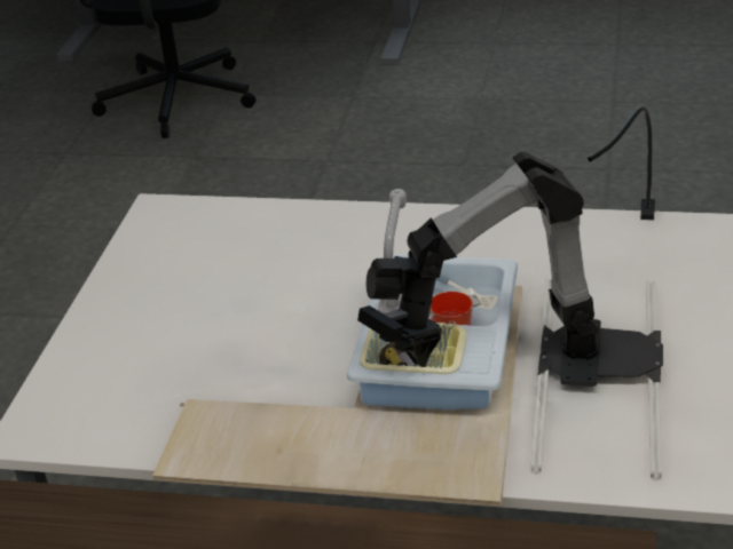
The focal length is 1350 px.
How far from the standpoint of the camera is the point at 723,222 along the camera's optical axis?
3.004 meters

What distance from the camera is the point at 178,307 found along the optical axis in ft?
9.477

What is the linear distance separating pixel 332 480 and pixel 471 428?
281 millimetres

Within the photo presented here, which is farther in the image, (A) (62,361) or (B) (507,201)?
(A) (62,361)

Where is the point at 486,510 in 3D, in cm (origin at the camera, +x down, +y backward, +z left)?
(58.7, -334.6, -29.7)

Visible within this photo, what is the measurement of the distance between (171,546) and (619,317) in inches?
40.23

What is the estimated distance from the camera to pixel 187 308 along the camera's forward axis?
9.458ft

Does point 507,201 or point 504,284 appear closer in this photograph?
point 507,201

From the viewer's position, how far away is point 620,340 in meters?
2.642

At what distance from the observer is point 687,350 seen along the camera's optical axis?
2640mm

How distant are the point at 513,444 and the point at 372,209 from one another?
2.882 ft

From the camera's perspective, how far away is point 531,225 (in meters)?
3.050

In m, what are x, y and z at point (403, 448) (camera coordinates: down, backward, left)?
(0.317, -2.447, -0.068)

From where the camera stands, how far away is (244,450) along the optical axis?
2.476 m

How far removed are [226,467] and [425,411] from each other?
15.22 inches

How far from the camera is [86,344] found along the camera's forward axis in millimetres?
2801

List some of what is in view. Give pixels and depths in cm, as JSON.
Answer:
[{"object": "yellow dish rack", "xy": [454, 364], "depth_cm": 248.7}, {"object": "blue toy sink", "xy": [479, 348], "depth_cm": 252.7}]
